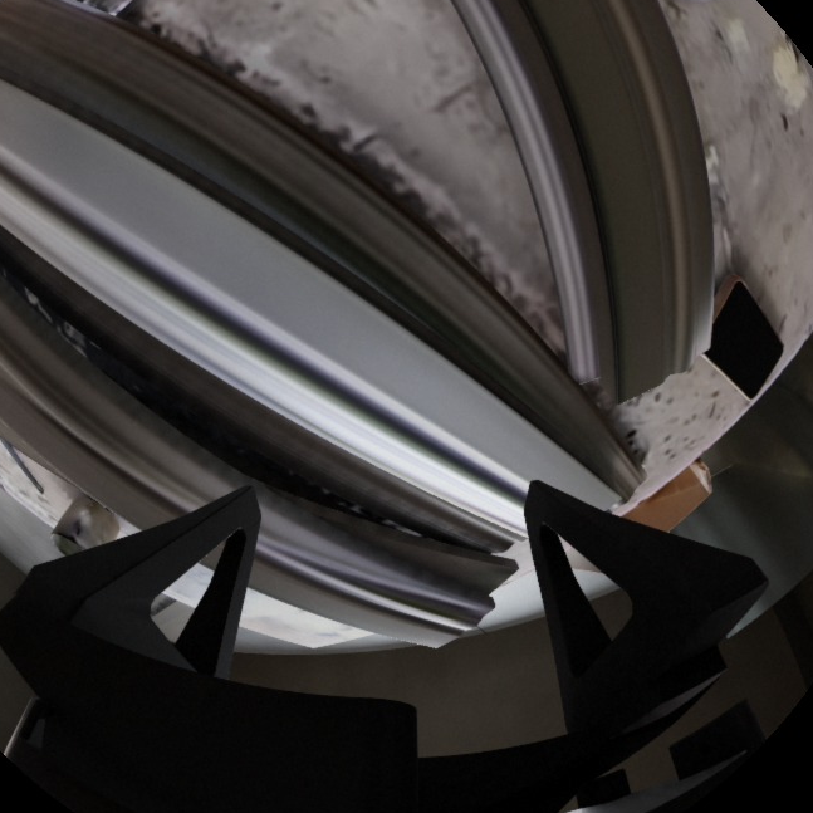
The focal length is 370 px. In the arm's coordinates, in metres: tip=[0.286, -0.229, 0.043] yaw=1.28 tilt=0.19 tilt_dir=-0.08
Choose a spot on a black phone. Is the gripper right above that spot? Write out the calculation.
Black phone: at (745, 337)
Spot straight below the gripper: (385, 398)
Offset right in the picture ≈ 0.274 m
Offset up in the picture ≈ 0.011 m
Picture right, in the arm's axes = (cos(yaw), sin(yaw)) = (cos(1.28), sin(1.28)) = (0.287, 0.958)
Picture up, in the arm's axes = (-sin(yaw), cos(yaw)) = (-0.958, 0.287)
Move = offset right × picture right + offset up × picture up = 0.274 × (0.287, 0.958) + 0.011 × (-0.958, 0.287) = (0.068, 0.266) m
Target = tip + move = (0.286, -0.229) + (0.068, 0.266) = (0.354, 0.037) m
Distance to move = √(0.068² + 0.266²) = 0.275 m
Lined up (within 0.02 m)? 0.275 ≥ 0.02, so no
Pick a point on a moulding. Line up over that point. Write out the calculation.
Moulding: at (513, 63)
Spot straight below the gripper: (385, 398)
Offset right in the picture ≈ 0.052 m
Offset up in the picture ≈ 0.137 m
Picture right, in the arm's axes = (cos(yaw), sin(yaw)) = (cos(1.28), sin(1.28)) = (0.287, 0.958)
Picture up, in the arm's axes = (-sin(yaw), cos(yaw)) = (-0.958, 0.287)
Move = offset right × picture right + offset up × picture up = 0.052 × (0.287, 0.958) + 0.137 × (-0.958, 0.287) = (-0.116, 0.089) m
Target = tip + move = (0.286, -0.229) + (-0.116, 0.089) = (0.170, -0.140) m
Distance to move = √((-0.116)² + 0.089²) = 0.146 m
Lined up before the move (within 0.02 m)? 0.146 ≥ 0.02, so no
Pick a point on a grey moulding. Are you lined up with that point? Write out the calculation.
Grey moulding: at (452, 559)
Spot straight below the gripper: (385, 398)
Offset right in the picture ≈ 0.046 m
Offset up in the picture ≈ -0.160 m
Picture right, in the arm's axes = (cos(yaw), sin(yaw)) = (cos(1.28), sin(1.28)) = (0.287, 0.958)
Picture up, in the arm's axes = (-sin(yaw), cos(yaw)) = (-0.958, 0.287)
Move = offset right × picture right + offset up × picture up = 0.046 × (0.287, 0.958) + (-0.160) × (-0.958, 0.287) = (0.166, -0.002) m
Target = tip + move = (0.286, -0.229) + (0.166, -0.002) = (0.452, -0.231) m
Distance to move = √(0.166² + (-0.002)²) = 0.166 m
Lined up (within 0.02 m)? 0.166 ≥ 0.02, so no
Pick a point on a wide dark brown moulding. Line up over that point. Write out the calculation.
Wide dark brown moulding: at (581, 33)
Spot straight below the gripper: (385, 398)
Offset right in the picture ≈ 0.070 m
Offset up in the picture ≈ 0.148 m
Picture right, in the arm's axes = (cos(yaw), sin(yaw)) = (cos(1.28), sin(1.28)) = (0.287, 0.958)
Picture up, in the arm's axes = (-sin(yaw), cos(yaw)) = (-0.958, 0.287)
Move = offset right × picture right + offset up × picture up = 0.070 × (0.287, 0.958) + 0.148 × (-0.958, 0.287) = (-0.122, 0.110) m
Target = tip + move = (0.286, -0.229) + (-0.122, 0.110) = (0.164, -0.119) m
Distance to move = √((-0.122)² + 0.110²) = 0.164 m
Lined up before the move (within 0.02 m)? 0.164 ≥ 0.02, so no
